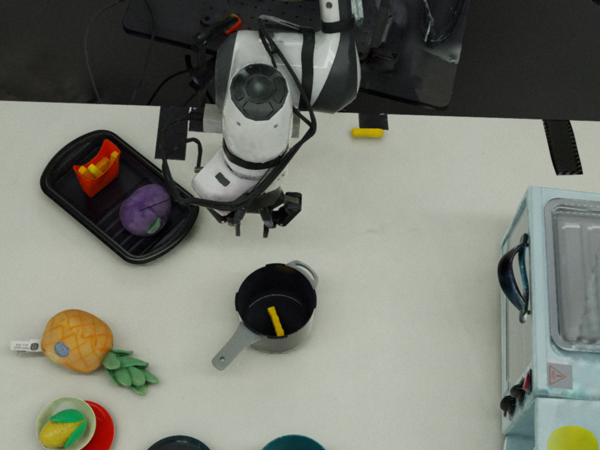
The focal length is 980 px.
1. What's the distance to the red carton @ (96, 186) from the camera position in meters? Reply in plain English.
The photo places the red carton @ (96, 186) at a depth of 1.56 m.
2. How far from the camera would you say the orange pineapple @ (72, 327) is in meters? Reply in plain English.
Seen from the camera, the orange pineapple @ (72, 327) lies at a depth of 1.38 m.
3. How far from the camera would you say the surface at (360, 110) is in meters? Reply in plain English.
The surface at (360, 110) is at a depth of 2.65 m.
